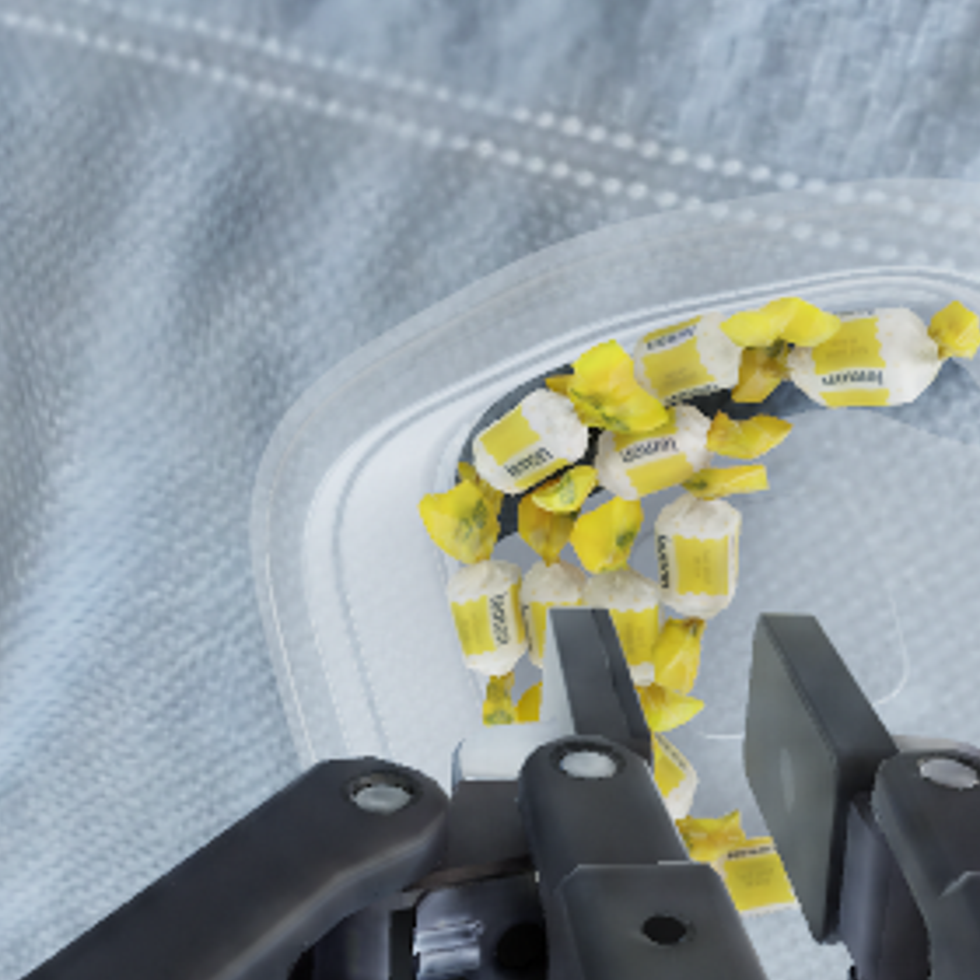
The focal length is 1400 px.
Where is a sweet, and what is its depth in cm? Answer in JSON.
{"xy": [705, 568], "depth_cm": 28.4}
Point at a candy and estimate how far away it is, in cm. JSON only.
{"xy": [512, 456], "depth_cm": 28.8}
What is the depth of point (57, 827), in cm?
36.5
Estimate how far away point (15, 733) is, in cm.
35.7
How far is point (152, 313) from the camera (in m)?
0.316
